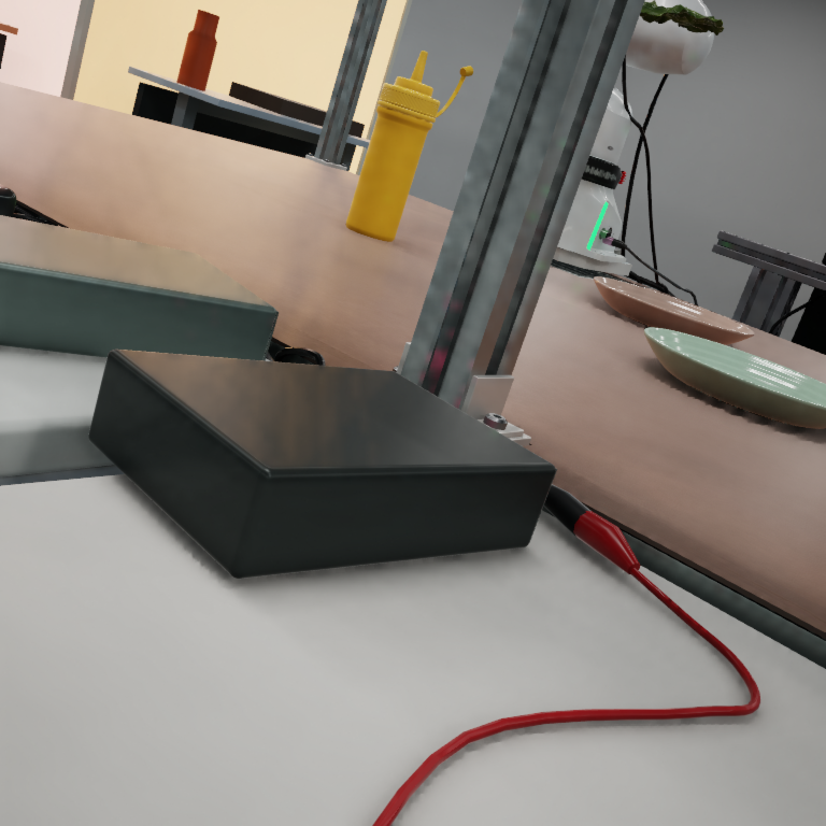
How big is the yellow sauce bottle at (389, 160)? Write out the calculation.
Physical size ≈ 13.8 cm
Edges: (365, 235), (405, 114)
Size in pixels = √((405 − 365)² + (235 − 114)²) = 127 px
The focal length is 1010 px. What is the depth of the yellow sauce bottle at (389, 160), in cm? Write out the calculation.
Depth = focal length × physical size ÷ size in pixels = 1010 × 13.8 ÷ 127 = 109.7 cm
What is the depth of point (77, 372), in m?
0.427
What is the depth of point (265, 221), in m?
0.989
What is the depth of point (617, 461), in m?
0.536
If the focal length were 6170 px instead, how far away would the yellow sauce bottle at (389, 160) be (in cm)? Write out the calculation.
Depth = focal length × physical size ÷ size in pixels = 6170 × 13.8 ÷ 127 = 670.4 cm
